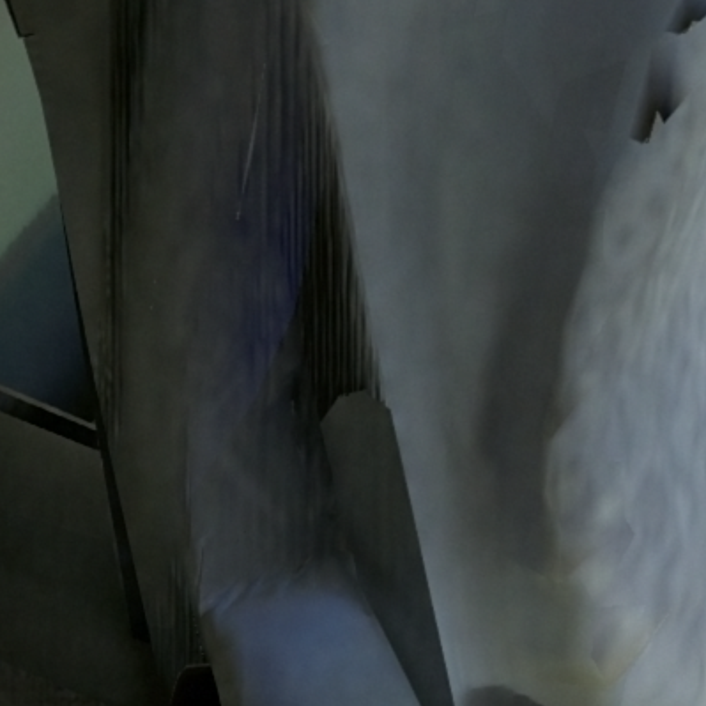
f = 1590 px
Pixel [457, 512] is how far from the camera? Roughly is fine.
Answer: 8 cm.
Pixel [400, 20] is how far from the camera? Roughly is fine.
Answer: 8 cm.
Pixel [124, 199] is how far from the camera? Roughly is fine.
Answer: 10 cm.
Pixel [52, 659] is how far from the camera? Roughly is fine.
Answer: 12 cm.
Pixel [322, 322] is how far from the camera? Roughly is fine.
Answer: 8 cm.
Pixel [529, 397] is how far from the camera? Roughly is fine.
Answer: 8 cm.
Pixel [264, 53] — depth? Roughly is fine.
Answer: 8 cm.
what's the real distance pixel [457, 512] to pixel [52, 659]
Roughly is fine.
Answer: 5 cm.
